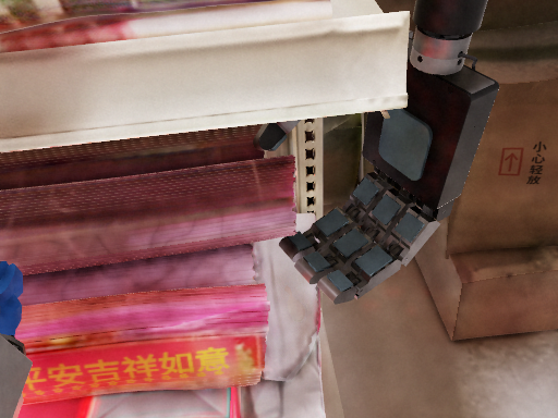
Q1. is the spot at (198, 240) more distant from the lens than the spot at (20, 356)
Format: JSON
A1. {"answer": true}

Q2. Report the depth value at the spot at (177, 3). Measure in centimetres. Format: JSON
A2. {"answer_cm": 16.8}

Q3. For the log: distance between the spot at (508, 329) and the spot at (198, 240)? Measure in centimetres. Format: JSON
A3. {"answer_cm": 114.9}

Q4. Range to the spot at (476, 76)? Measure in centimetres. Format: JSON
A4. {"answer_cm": 37.2}

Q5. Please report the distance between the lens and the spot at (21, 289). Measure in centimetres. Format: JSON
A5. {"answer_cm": 34.1}

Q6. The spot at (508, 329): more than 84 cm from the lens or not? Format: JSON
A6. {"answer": true}

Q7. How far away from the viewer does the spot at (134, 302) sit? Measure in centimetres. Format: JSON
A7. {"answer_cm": 39.8}

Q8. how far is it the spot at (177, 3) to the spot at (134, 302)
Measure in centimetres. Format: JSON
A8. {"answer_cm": 28.8}

